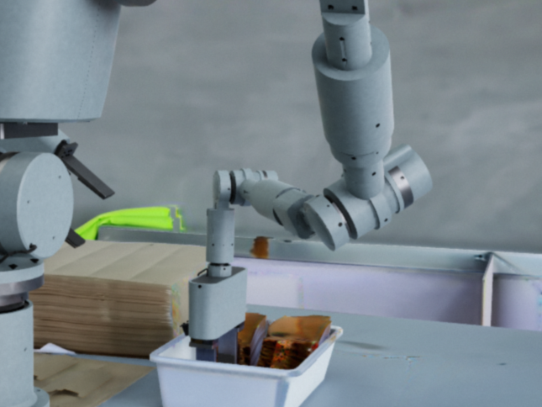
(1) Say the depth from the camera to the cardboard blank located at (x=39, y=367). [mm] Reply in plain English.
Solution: About 1603 millimeters from the camera.
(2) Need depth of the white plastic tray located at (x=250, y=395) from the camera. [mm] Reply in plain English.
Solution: The depth is 1373 millimeters.
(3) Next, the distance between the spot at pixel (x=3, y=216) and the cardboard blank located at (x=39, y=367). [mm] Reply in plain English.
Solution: That's roughly 755 millimeters.
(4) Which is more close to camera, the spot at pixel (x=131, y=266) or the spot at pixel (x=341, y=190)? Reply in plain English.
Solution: The spot at pixel (x=341, y=190) is closest.
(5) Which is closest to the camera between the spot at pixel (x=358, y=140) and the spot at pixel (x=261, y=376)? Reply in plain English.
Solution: The nearer one is the spot at pixel (x=358, y=140).
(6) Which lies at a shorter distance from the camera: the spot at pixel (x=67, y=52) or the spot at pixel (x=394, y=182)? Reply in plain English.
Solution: I'd say the spot at pixel (x=67, y=52).
